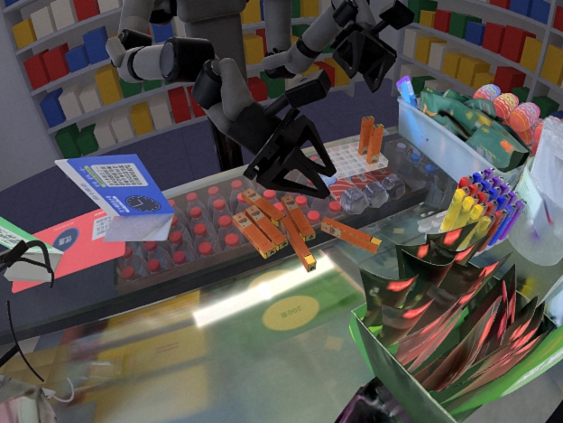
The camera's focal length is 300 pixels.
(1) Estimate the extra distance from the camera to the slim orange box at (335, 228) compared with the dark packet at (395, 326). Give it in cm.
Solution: 15.3 cm
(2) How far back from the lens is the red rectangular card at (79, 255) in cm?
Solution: 37.8 cm
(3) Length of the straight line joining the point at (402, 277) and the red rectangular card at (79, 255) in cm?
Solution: 43.7 cm
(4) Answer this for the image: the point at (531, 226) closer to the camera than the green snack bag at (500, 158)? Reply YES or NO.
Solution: YES
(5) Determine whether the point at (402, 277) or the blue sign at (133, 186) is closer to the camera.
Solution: the point at (402, 277)
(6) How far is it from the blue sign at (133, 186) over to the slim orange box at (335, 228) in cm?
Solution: 26.6 cm
